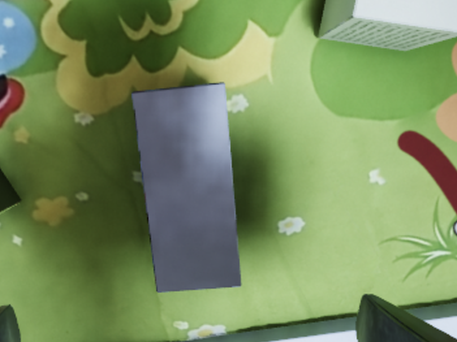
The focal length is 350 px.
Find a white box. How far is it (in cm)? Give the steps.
Pixel: (193, 239)
Edge pixels: (178, 87), (199, 289)
Size in pixels = √((199 − 178)² + (289 − 87)²) = 203 px
True size ≈ 8.1 cm
Depth = focal length × true size / size in pixels = 350 × 8.1 / 203 = 14.0 cm
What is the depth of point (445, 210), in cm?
17.3
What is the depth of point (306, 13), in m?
0.16
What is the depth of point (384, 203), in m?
0.17
